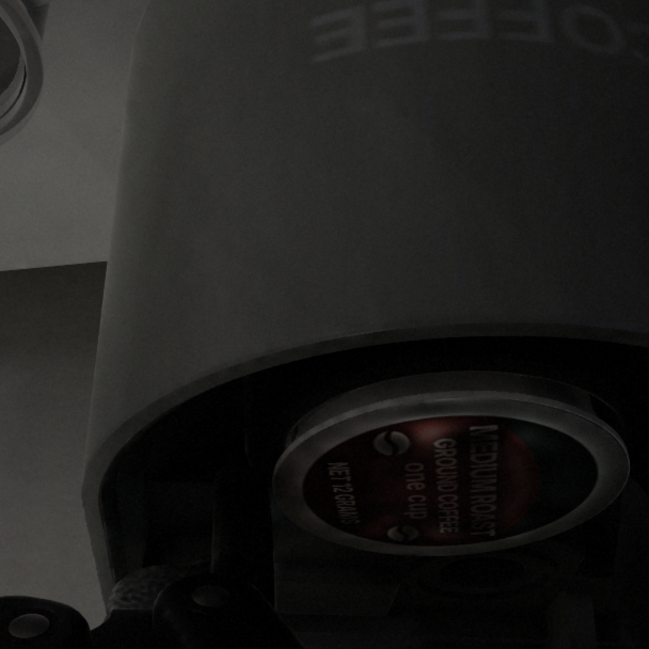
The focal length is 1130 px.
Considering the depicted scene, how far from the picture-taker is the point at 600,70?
0.144 m

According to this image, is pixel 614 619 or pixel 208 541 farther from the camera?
pixel 614 619

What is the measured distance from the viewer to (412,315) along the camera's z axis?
122 millimetres

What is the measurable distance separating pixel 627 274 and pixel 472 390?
0.029m

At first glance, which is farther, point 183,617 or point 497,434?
point 497,434

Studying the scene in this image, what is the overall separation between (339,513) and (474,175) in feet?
0.204

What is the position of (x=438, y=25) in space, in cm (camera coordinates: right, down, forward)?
(1.4, -3.8, 14.5)

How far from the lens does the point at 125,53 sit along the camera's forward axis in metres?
0.462

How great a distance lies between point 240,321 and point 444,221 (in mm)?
26

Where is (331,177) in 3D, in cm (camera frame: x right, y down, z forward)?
(0.1, -1.7, 13.5)

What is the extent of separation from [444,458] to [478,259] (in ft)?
0.132

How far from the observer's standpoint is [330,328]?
0.124 metres

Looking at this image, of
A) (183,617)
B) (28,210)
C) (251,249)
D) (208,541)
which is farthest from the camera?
(28,210)

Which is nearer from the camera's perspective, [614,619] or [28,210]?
[614,619]

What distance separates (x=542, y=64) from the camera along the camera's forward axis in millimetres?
142

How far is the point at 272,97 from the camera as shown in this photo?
0.146 m

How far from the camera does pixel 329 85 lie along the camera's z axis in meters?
0.143

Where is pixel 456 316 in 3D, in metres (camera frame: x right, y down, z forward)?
(0.014, -0.001, 0.121)

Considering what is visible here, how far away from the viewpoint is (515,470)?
15.9 cm

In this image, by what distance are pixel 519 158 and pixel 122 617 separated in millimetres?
69

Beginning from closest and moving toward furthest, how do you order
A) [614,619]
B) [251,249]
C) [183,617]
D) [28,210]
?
[183,617] < [251,249] < [614,619] < [28,210]

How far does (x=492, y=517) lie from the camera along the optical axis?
0.172 m

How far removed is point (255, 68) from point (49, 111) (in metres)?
0.363
